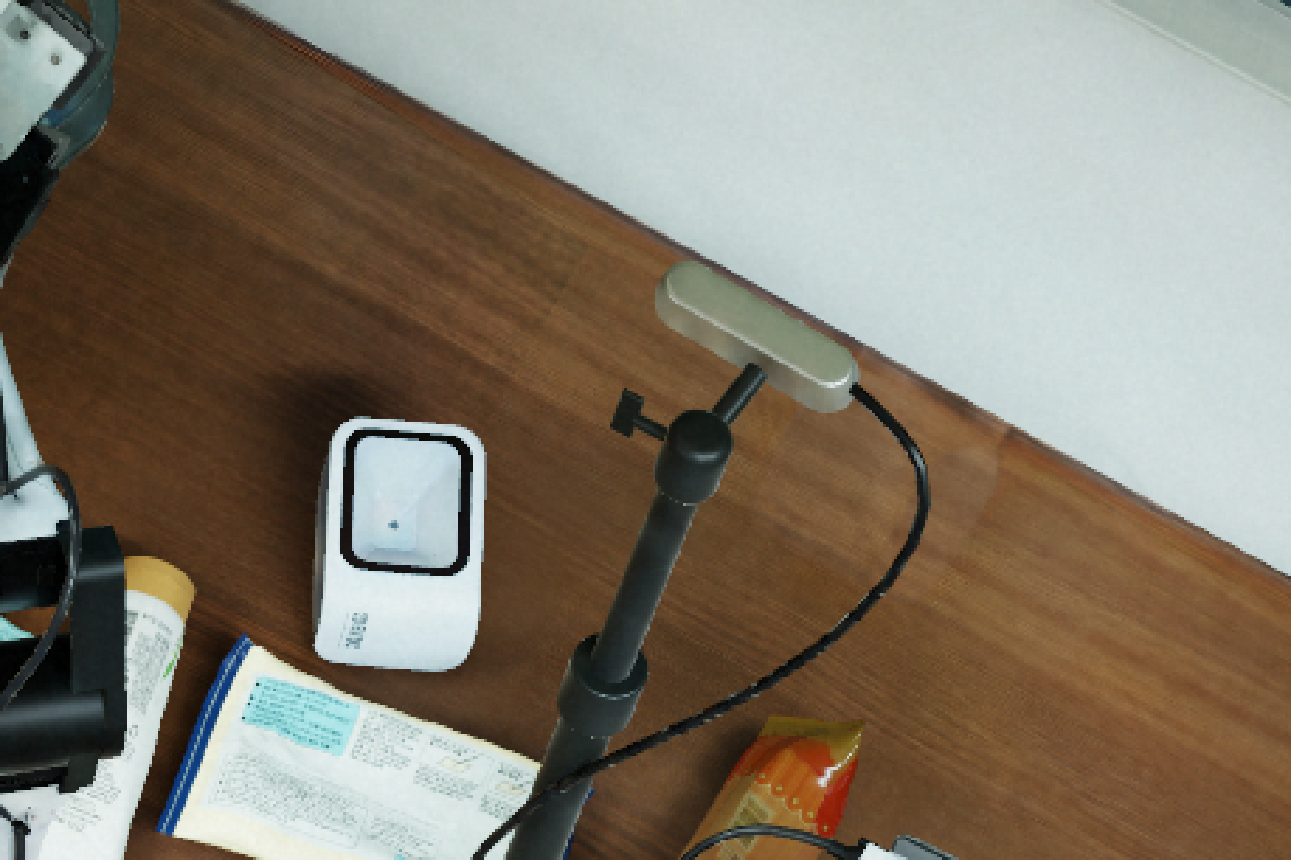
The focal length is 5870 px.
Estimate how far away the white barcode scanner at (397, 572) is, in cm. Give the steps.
True span ≈ 13.8 cm
Opposite edges: (393, 668), (404, 422)
Span in pixels = √((404 - 393)² + (668 - 422)²) = 246 px
Depth = focal length · true span / span in pixels = 5870 · 13.8 / 246 = 329.3 cm
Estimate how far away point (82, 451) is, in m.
3.327
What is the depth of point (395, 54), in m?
3.502
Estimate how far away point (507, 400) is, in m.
3.416
